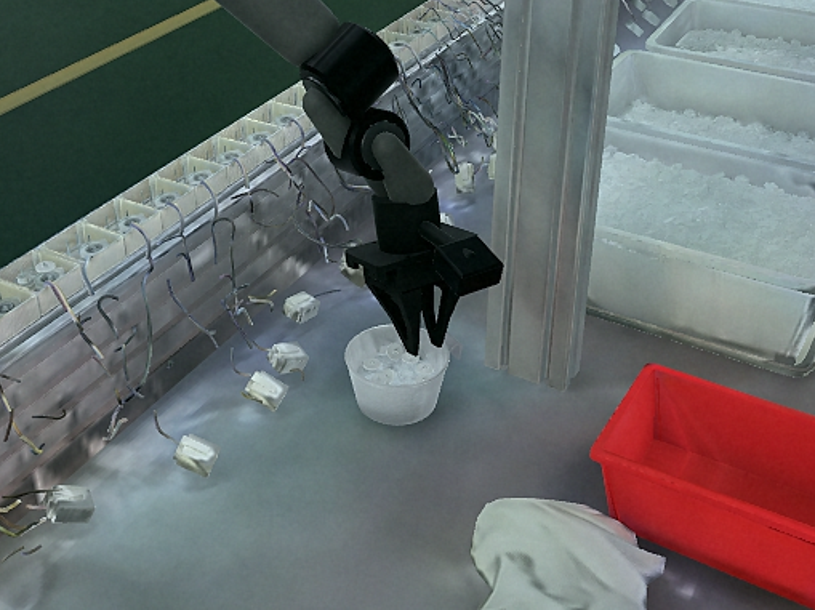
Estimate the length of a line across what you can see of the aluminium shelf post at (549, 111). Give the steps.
Actual size ≈ 8.9 cm
Endpoints: (497, 106), (606, 117)
Apparent size = sqrt((606 - 497)^2 + (117 - 106)^2) = 110 px
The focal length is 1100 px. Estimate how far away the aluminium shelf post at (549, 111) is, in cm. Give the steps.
Depth = focal length * actual size / apparent size = 1100 * 8.9 / 110 = 89.0 cm
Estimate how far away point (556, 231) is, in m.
0.954
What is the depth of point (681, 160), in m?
1.216
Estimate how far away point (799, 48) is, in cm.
156.3
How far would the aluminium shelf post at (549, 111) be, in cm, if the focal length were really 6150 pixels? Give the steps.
Depth = focal length * actual size / apparent size = 6150 * 8.9 / 110 = 497.6 cm
